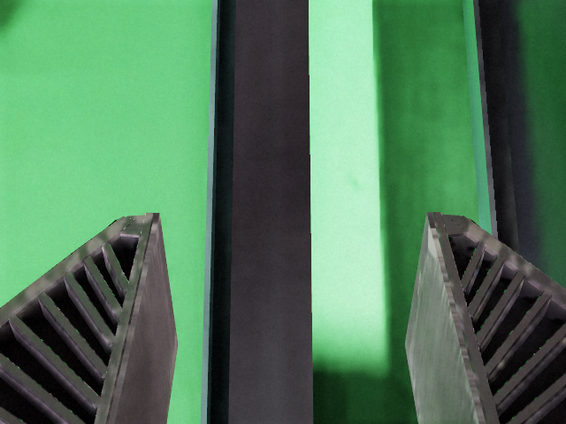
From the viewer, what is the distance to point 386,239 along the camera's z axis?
161mm

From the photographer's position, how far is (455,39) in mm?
174

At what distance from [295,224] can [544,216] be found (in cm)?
6.0

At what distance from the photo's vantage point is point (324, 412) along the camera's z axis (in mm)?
152

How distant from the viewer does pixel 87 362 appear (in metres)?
0.067

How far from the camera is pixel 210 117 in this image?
0.159m

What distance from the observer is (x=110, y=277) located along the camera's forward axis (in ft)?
0.258

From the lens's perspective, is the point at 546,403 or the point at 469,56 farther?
the point at 469,56

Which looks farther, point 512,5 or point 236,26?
point 512,5

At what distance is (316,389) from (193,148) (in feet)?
0.214

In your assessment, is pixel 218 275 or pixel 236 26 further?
pixel 218 275

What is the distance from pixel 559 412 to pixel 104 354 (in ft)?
0.152

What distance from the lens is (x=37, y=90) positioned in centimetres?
17.0

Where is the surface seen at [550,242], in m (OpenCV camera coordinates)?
(0.056, 0.006, 0.140)

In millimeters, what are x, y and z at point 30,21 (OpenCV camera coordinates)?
(-66, -50, 175)

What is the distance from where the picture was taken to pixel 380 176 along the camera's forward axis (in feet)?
0.541

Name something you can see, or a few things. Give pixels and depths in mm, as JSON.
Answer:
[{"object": "black metal frame bar", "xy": [276, 268], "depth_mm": 115}]

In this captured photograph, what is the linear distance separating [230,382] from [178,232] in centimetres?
5.8
